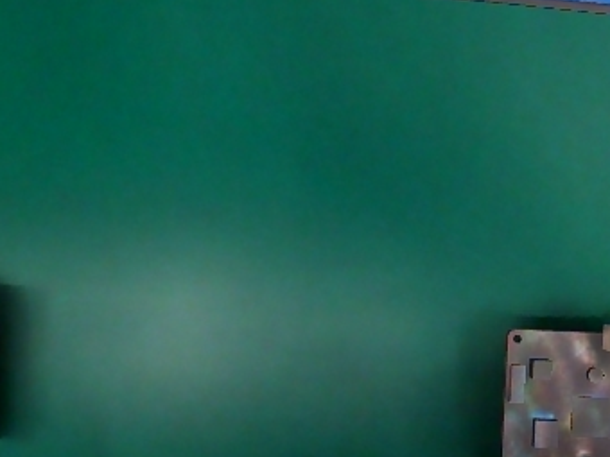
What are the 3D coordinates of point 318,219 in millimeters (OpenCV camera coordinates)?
(5, -1, 121)

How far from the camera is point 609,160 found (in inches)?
4.43

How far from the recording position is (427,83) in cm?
12.1

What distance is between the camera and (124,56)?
0.432 ft

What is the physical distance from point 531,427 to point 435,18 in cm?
9.9

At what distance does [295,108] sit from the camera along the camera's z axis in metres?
0.125

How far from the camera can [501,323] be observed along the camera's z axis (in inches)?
4.41

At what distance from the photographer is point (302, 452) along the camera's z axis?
116mm

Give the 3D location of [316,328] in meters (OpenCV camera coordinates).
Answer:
(0.004, 0.026, 0.118)

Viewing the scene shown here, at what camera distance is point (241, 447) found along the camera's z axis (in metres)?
0.118

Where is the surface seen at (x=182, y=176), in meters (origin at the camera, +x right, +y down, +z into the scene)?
(-0.028, -0.011, 0.127)

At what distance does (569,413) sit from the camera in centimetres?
9.3

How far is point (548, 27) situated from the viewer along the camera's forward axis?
11.8cm
